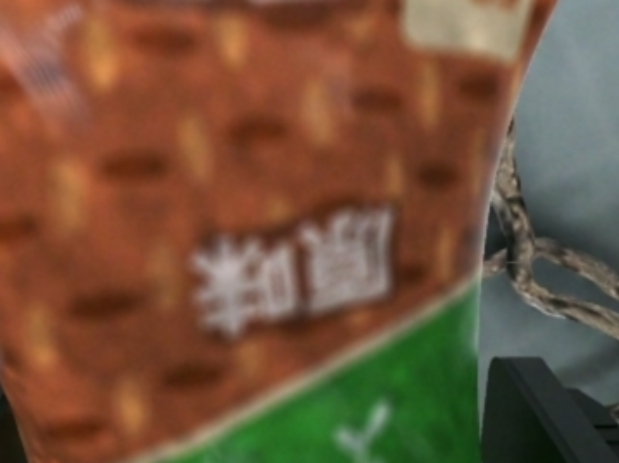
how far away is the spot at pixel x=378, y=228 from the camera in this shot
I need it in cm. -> 9.5 centimeters.
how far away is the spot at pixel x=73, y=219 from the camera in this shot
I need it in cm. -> 8.4 centimeters.
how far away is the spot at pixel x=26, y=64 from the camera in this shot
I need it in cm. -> 7.9 centimeters.
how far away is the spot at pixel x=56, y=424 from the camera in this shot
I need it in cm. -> 9.8 centimeters.
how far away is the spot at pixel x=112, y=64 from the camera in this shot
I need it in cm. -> 8.0 centimeters.
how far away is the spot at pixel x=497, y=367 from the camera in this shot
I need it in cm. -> 12.7 centimeters.
